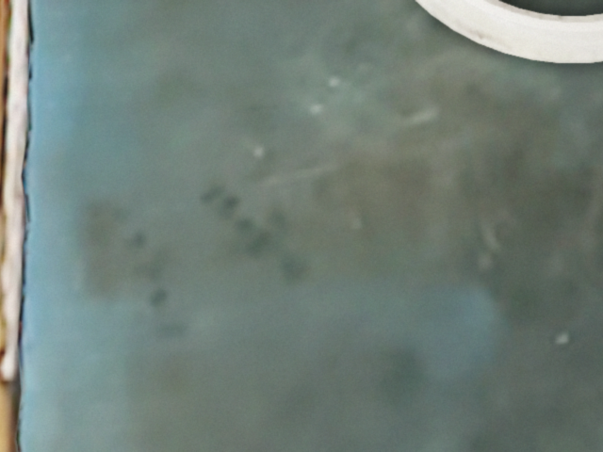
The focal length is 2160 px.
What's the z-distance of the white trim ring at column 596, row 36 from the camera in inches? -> Roughly 17.5 in.
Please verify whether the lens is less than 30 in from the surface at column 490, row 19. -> Yep.
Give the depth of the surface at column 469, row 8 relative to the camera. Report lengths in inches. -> Roughly 17.5 in.
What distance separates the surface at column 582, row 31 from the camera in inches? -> Roughly 17.4 in.
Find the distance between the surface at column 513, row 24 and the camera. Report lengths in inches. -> Roughly 17.4 in.
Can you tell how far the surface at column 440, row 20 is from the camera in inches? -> Roughly 17.8 in.
